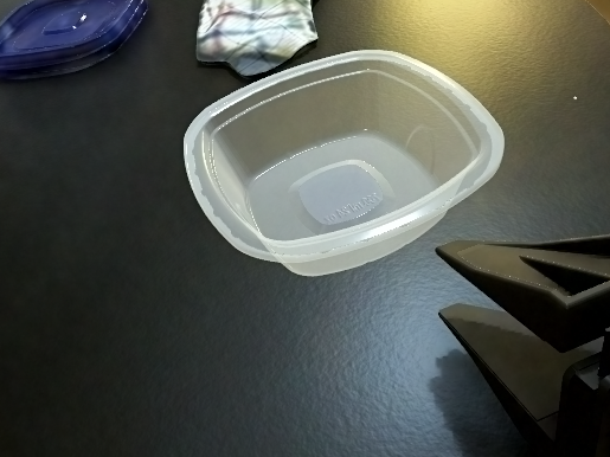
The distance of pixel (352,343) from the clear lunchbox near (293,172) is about 0.151 m.
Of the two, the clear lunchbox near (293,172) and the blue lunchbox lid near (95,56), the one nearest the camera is the clear lunchbox.
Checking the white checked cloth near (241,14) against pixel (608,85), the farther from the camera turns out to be the white checked cloth near (241,14).
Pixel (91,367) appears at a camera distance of 0.300 m.
